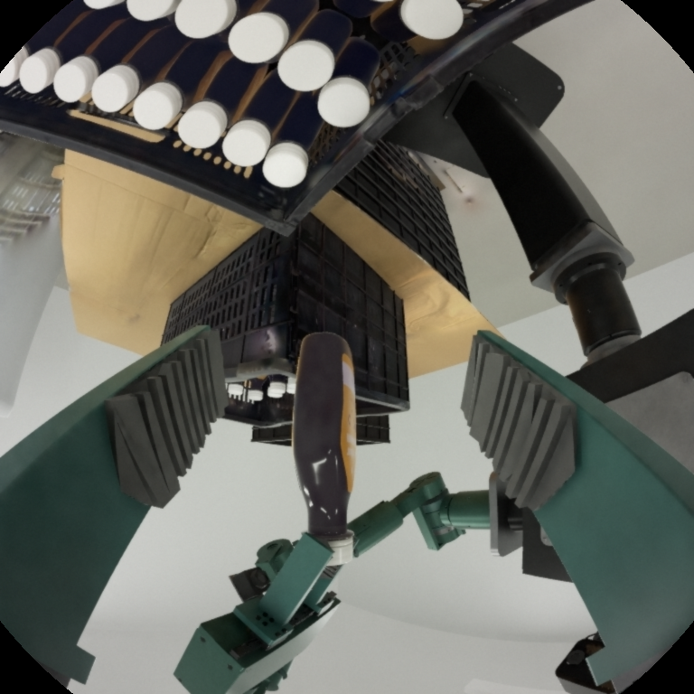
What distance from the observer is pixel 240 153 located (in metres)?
0.200

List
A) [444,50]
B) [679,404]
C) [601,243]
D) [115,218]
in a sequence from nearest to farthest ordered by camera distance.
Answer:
[444,50] < [679,404] < [601,243] < [115,218]

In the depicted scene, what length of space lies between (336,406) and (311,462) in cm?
4.0

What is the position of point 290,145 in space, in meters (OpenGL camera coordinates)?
(-0.046, 0.166, -0.210)

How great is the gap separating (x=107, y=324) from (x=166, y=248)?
524 millimetres

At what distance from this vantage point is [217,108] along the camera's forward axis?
0.553 feet

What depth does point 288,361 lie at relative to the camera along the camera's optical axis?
332 mm

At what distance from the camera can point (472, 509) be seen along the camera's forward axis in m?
0.475

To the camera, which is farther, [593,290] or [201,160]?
[593,290]

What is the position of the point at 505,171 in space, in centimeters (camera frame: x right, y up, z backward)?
(30.9, 34.2, -46.9)

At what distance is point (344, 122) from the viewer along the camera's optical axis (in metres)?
0.180

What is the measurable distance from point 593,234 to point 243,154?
16.82 inches

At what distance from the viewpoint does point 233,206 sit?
0.758ft

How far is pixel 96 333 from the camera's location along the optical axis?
0.841 meters

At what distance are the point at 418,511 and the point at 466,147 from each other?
1.019m

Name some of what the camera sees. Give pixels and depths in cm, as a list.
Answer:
- dark bottle (329, 435): 18.6 cm

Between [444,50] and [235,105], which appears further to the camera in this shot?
[235,105]

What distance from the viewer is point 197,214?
1.430 feet
